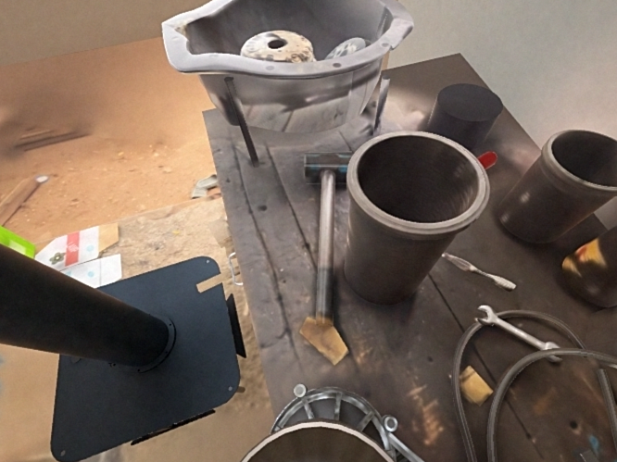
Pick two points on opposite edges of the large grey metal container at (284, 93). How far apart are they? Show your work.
Physical size ≈ 32.2 cm
Edge pixels: (208, 95), (397, 1)
Size in pixels = sqrt((397 - 208)^2 + (95 - 1)^2) = 211 px
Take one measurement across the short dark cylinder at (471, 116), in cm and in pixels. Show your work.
Physical size ≈ 11.2 cm
Edge pixels: (435, 101), (492, 125)
Size in pixels = sqrt((492 - 435)^2 + (125 - 101)^2) = 62 px
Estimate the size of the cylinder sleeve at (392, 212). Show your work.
Physical size ≈ 18.3 cm
Edge pixels: (344, 269), (453, 141)
Size in pixels = sqrt((453 - 344)^2 + (269 - 141)^2) = 168 px
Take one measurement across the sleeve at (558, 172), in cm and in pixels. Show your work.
Physical size ≈ 11.0 cm
Edge pixels: (542, 147), (587, 216)
Size in pixels = sqrt((587 - 542)^2 + (216 - 147)^2) = 82 px
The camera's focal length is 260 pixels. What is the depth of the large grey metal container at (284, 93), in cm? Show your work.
Distance from the camera = focal length * physical size / size in pixels = 260 * 32.2 / 211 = 39.7 cm
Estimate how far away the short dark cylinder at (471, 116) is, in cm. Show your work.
Distance from the camera = focal length * physical size / size in pixels = 260 * 11.2 / 62 = 47.0 cm
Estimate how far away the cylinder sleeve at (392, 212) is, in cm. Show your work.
Distance from the camera = focal length * physical size / size in pixels = 260 * 18.3 / 168 = 28.3 cm
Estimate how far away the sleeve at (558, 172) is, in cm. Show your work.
Distance from the camera = focal length * physical size / size in pixels = 260 * 11.0 / 82 = 34.9 cm
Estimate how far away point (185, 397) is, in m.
0.770
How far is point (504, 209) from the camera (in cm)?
41.8
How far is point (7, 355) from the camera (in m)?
0.852
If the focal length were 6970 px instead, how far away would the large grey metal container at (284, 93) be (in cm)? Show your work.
Distance from the camera = focal length * physical size / size in pixels = 6970 * 32.2 / 211 = 1063.7 cm
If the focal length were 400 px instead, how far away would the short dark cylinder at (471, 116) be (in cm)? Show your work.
Distance from the camera = focal length * physical size / size in pixels = 400 * 11.2 / 62 = 72.3 cm
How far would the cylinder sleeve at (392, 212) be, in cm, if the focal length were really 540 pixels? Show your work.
Distance from the camera = focal length * physical size / size in pixels = 540 * 18.3 / 168 = 58.8 cm
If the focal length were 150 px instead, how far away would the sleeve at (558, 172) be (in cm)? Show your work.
Distance from the camera = focal length * physical size / size in pixels = 150 * 11.0 / 82 = 20.1 cm
